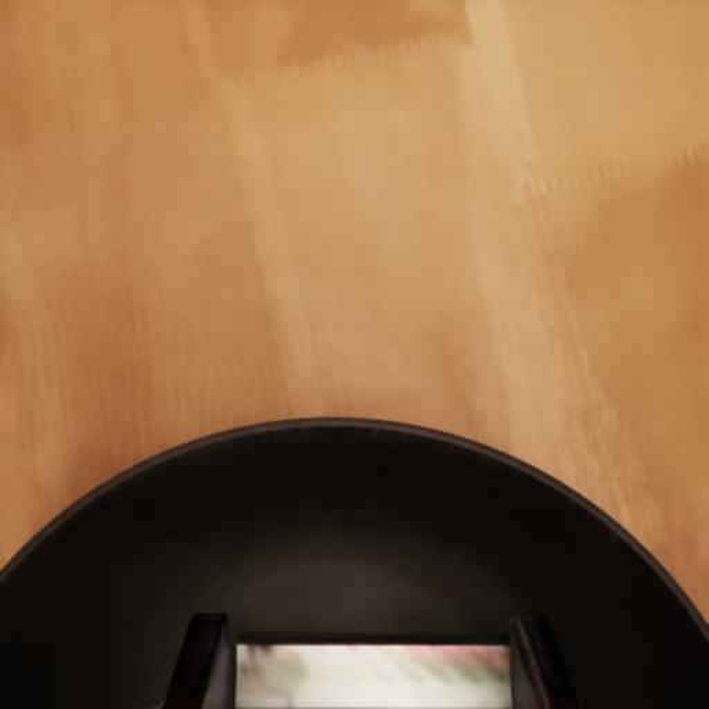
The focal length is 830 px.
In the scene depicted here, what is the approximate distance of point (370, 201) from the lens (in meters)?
0.248

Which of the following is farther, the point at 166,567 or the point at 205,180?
the point at 205,180

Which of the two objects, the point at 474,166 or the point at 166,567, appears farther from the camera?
the point at 474,166

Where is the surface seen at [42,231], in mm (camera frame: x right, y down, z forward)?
(-93, -37, 248)

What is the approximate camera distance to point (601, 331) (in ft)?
0.809

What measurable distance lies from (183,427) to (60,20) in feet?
0.420

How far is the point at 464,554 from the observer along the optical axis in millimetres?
215

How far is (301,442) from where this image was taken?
0.180m

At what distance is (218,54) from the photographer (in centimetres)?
25.0

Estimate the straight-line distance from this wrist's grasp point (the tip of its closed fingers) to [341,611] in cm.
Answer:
4.4

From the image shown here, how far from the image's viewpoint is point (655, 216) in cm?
24.8

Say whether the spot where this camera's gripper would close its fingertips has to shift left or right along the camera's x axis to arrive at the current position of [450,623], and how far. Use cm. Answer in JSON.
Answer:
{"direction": "right", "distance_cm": 2.2}

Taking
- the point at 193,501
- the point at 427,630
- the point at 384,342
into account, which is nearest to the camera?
the point at 193,501

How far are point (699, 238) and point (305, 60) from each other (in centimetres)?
12.9

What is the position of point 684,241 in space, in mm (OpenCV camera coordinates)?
(98, -34, 247)

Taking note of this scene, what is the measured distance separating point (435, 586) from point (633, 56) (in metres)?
0.166

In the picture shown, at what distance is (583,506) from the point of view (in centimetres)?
15.9

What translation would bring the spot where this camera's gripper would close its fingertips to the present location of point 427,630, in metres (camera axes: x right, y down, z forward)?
(0.016, 0.012, 0.042)

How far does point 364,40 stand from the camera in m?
0.250

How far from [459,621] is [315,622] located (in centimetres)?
3.8

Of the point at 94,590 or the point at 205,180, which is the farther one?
the point at 205,180

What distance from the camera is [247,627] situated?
0.222 meters

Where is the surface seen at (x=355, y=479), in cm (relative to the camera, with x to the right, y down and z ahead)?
(0.0, 3.1, 20.5)

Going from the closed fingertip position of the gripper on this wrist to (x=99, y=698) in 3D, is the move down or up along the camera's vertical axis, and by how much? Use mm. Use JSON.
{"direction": "down", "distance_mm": 27}

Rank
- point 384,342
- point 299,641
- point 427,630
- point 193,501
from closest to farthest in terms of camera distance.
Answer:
point 299,641 → point 193,501 → point 427,630 → point 384,342

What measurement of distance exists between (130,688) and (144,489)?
0.236 ft

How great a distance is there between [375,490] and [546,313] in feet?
0.260
